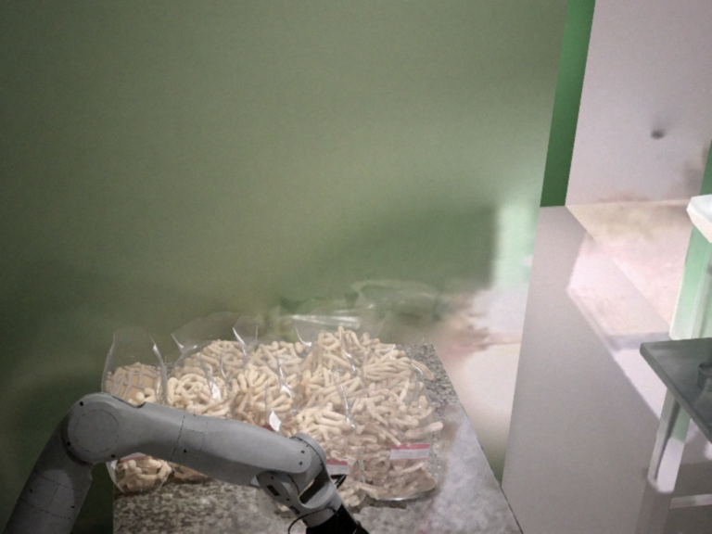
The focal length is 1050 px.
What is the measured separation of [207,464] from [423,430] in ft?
2.597

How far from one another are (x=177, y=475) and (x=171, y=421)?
0.844m

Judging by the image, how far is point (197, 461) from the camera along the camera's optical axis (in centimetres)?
162.3

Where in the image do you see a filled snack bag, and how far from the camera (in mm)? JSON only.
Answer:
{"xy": [387, 421], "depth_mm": 2265}

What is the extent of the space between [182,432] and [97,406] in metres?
0.135

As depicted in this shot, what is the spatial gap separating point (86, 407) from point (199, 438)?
17.8 cm

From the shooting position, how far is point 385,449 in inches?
90.55

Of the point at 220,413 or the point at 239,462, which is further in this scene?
the point at 220,413

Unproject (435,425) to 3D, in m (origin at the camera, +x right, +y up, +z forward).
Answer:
(0.177, -0.355, 2.338)

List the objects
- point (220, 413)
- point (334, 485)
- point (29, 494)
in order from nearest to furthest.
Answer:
point (29, 494), point (334, 485), point (220, 413)

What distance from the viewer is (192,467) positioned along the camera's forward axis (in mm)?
1644

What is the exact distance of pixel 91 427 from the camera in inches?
61.74

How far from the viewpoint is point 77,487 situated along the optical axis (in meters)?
1.580

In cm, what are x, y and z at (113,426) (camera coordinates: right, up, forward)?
(-36.5, -24.1, 157.7)

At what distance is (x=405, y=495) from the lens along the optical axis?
234.6 cm

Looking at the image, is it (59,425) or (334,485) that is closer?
(59,425)

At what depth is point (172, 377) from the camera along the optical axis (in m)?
2.413

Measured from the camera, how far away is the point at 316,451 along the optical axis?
1.682 m
